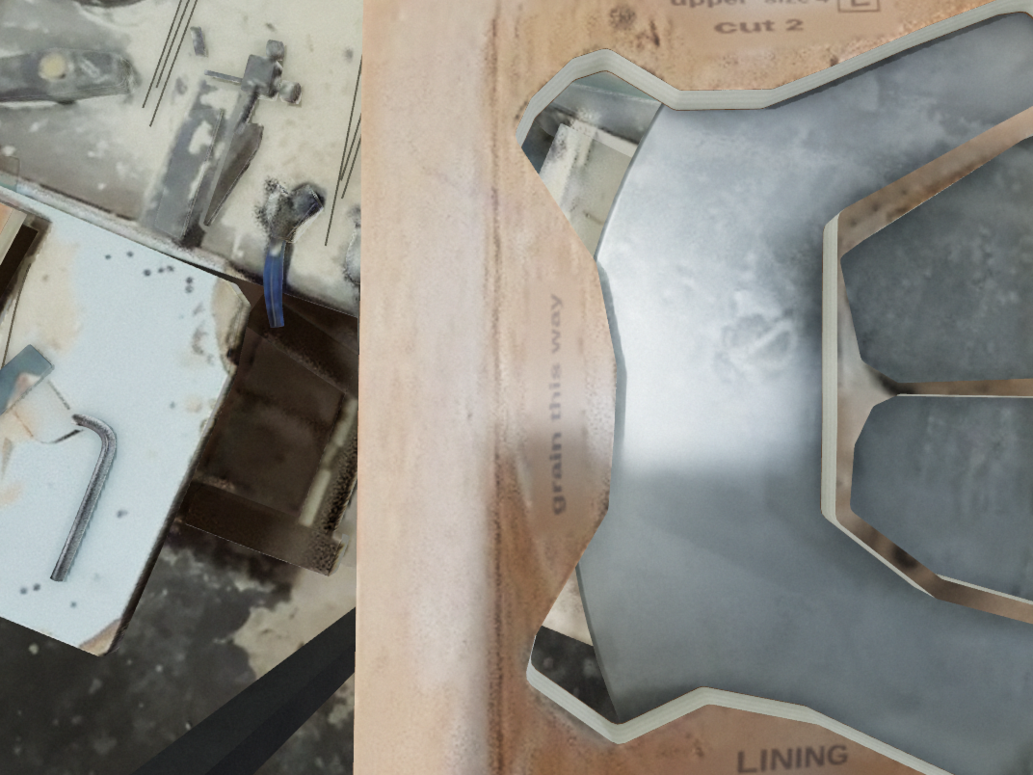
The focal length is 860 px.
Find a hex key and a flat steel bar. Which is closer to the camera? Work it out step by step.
Hex key: at (66, 561), depth ≈ 56.3 cm
Flat steel bar: at (186, 189), depth ≈ 62.9 cm
Depths: 56.3 < 62.9
Closer: hex key
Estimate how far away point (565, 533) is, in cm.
18.9
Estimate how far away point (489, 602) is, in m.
0.19
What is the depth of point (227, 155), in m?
0.63
